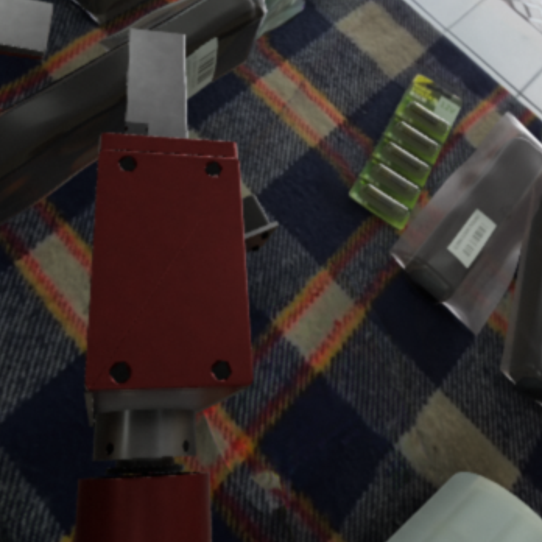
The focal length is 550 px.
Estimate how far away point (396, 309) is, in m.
0.391
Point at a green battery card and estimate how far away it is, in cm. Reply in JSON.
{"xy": [405, 162], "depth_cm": 43.6}
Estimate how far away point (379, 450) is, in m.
0.347
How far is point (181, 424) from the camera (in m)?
0.196
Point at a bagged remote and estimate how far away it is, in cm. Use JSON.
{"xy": [452, 263], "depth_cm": 38.9}
